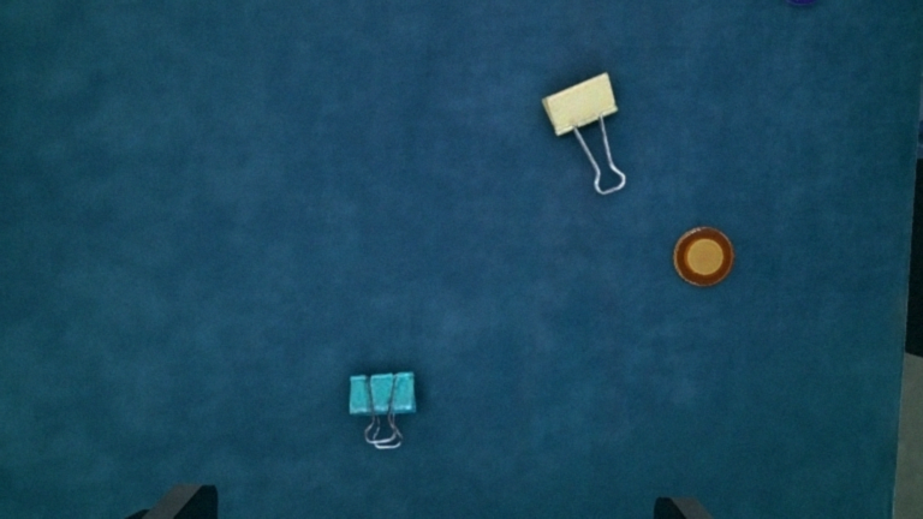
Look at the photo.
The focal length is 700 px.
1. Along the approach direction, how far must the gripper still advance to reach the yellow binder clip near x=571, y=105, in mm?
203 millimeters
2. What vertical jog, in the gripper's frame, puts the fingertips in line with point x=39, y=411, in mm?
down by 37 millimeters
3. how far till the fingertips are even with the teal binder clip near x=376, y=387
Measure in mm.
209 millimeters
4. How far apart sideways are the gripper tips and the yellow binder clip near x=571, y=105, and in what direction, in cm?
right by 6.4 centimeters
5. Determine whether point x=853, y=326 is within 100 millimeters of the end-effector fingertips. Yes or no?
no
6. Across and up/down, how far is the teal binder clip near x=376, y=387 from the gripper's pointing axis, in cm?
left by 3.2 centimeters and down by 2.3 centimeters
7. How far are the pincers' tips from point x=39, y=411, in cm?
30.3 centimeters
